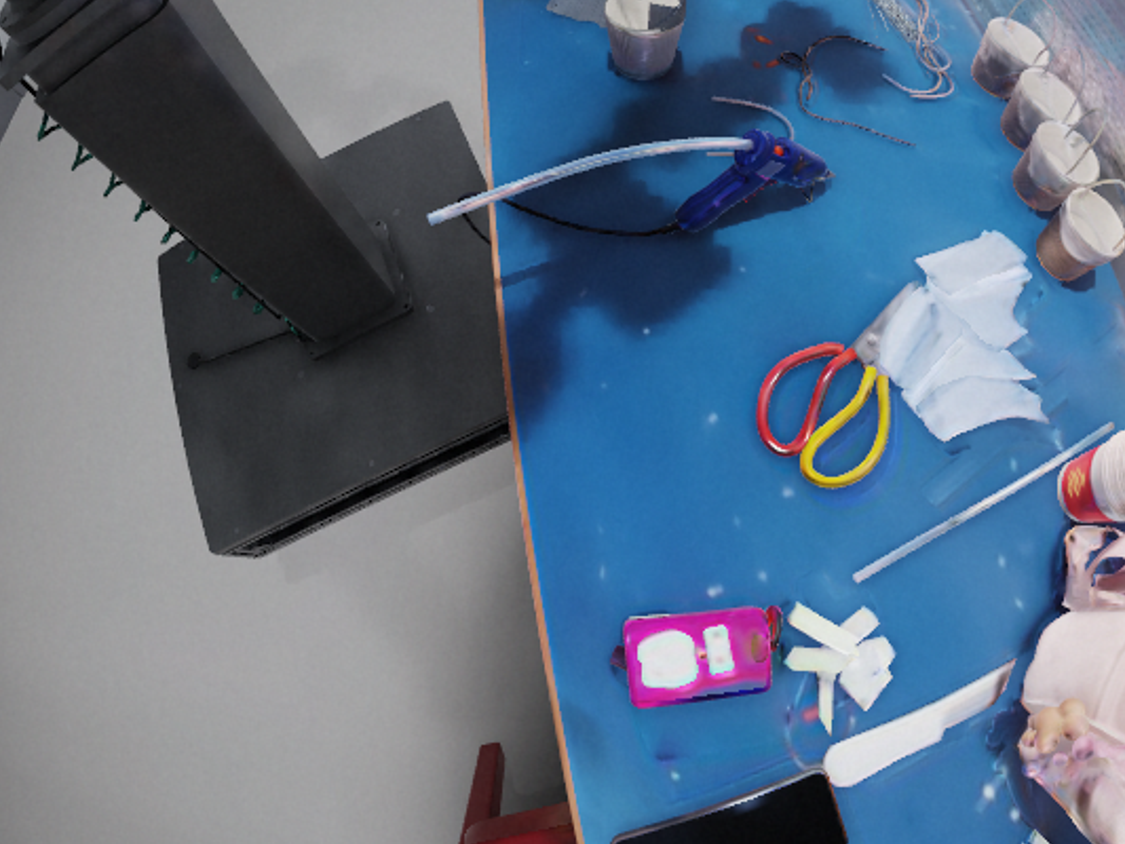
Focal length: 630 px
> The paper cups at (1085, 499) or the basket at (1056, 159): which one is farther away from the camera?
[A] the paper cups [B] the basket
[B]
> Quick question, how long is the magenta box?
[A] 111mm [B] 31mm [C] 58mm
[A]
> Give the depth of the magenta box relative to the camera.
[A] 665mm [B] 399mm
[B]
